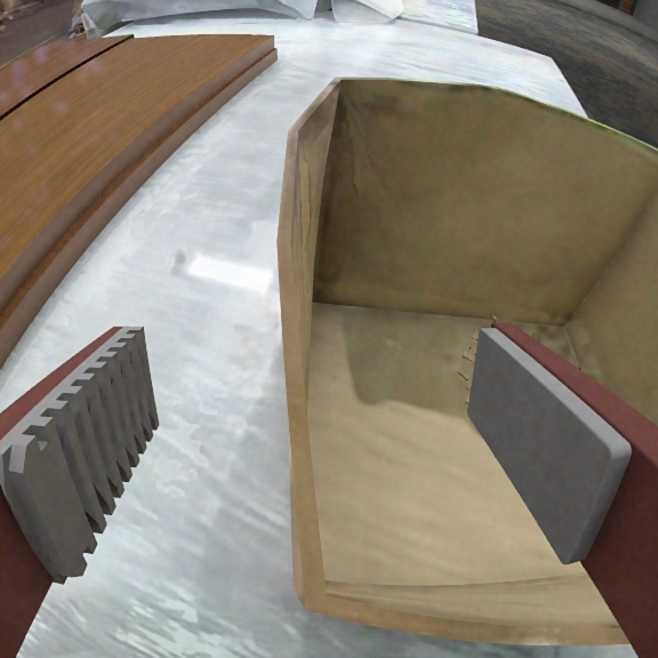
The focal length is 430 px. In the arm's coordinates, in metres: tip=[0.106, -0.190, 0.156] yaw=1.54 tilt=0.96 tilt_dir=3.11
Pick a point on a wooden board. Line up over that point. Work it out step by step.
Wooden board: at (11, 332)
Spot straight below the gripper: (311, 534)
Gap right in the image ~ -0.244 m
Gap up in the image ~ 0.136 m
Image right, in the arm's axes = (cos(yaw), sin(yaw)) = (cos(1.54), sin(1.54)) = (0.031, 1.000)
Image up, in the arm's axes = (-sin(yaw), cos(yaw)) = (-1.000, 0.031)
Move = gap right * image right + gap up * image up = -0.244 * (0.031, 1.000) + 0.136 * (-1.000, 0.031) = (-0.144, -0.240) m
Target = tip + move = (0.106, -0.190) + (-0.144, -0.240) = (-0.038, -0.430) m
Distance to move = sqrt((-0.144)**2 + (-0.240)**2) = 0.280 m
Lined up before moving (within 0.02 m)? 0.280 >= 0.02, so no
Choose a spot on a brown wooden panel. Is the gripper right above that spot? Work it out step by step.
Brown wooden panel: at (9, 208)
Spot straight below the gripper: (311, 534)
Gap right in the image ~ -0.291 m
Gap up in the image ~ 0.259 m
Image right, in the arm's axes = (cos(yaw), sin(yaw)) = (cos(1.54), sin(1.54)) = (0.031, 1.000)
Image up, in the arm's axes = (-sin(yaw), cos(yaw)) = (-1.000, 0.031)
Move = gap right * image right + gap up * image up = -0.291 * (0.031, 1.000) + 0.259 * (-1.000, 0.031) = (-0.268, -0.283) m
Target = tip + move = (0.106, -0.190) + (-0.268, -0.283) = (-0.162, -0.473) m
Distance to move = sqrt((-0.268)**2 + (-0.283)**2) = 0.390 m
Lined up (within 0.02 m)? 0.390 >= 0.02, so no
